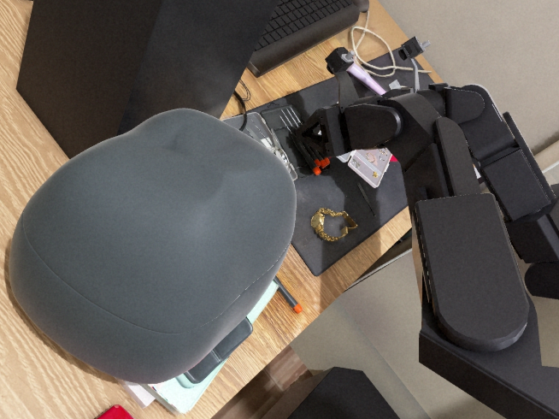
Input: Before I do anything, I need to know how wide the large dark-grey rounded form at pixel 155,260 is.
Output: 24.9cm
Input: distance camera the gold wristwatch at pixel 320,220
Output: 77.7cm
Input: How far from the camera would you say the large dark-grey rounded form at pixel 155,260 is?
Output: 40.7cm
